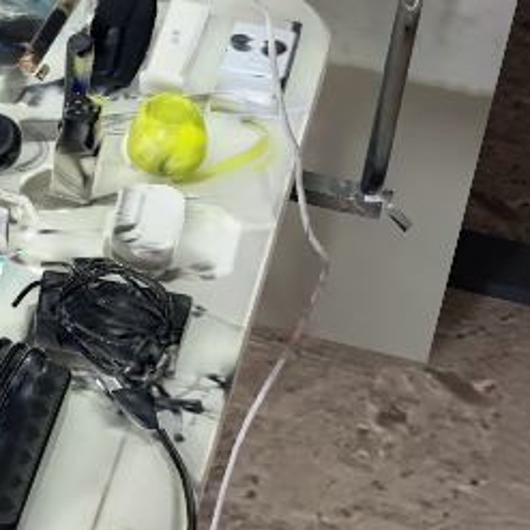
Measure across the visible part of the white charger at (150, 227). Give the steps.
Physical span ≈ 5.6 cm
Edge pixels: (113, 221), (179, 232)
Apparent span = √((179 - 113)² + (232 - 221)²) = 67 px
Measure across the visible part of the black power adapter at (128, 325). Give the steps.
Physical span ≈ 13.5 cm
Edge pixels: (32, 283), (182, 349)
Apparent span = √((182 - 32)² + (349 - 283)²) = 164 px
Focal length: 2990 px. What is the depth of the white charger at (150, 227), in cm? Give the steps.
Distance = focal length × physical span / apparent span = 2990 × 5.6 / 67 = 249.9 cm
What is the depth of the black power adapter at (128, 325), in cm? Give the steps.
Distance = focal length × physical span / apparent span = 2990 × 13.5 / 164 = 246.1 cm
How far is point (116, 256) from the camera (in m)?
2.519
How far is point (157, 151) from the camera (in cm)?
257.2
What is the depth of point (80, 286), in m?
2.438
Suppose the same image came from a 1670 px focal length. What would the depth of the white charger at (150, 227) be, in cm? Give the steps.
Distance = focal length × physical span / apparent span = 1670 × 5.6 / 67 = 139.6 cm
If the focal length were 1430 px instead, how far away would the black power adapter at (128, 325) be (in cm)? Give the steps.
Distance = focal length × physical span / apparent span = 1430 × 13.5 / 164 = 117.7 cm
